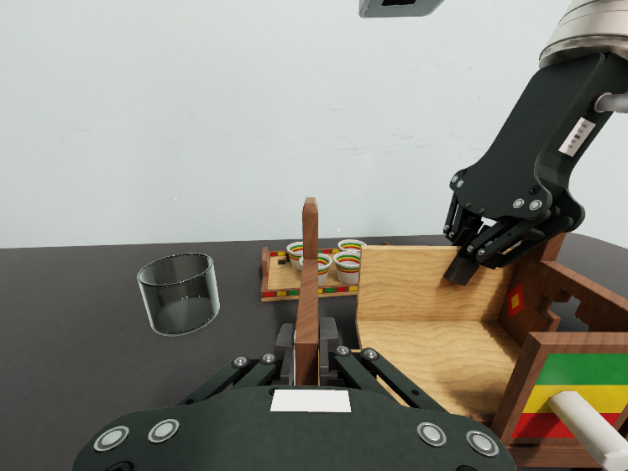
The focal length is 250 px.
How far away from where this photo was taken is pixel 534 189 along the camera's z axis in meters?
0.133

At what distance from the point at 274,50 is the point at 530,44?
412 millimetres

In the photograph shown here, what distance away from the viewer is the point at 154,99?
1.231 feet

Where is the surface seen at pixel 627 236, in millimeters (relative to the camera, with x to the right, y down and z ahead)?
(716, 1, 555)

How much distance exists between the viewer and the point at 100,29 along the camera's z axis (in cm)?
34.0

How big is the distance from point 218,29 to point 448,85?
36.5cm

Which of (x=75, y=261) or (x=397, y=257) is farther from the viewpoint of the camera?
(x=75, y=261)

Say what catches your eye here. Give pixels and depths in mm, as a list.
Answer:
- end board (310,278): 145 mm
- dark glass (188,302): 226 mm

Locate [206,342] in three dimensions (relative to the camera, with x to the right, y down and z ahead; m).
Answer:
(-0.098, 0.098, 0.228)

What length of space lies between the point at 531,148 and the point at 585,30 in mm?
58

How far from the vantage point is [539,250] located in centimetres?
16.4

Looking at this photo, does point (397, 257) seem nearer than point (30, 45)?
Yes

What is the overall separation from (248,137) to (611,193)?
743 mm

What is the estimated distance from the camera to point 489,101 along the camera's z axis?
16.54 inches

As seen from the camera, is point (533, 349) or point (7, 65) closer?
point (533, 349)

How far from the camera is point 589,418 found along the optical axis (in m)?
0.097

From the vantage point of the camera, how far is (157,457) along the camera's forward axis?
2.00 inches

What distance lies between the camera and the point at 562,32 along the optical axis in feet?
0.442
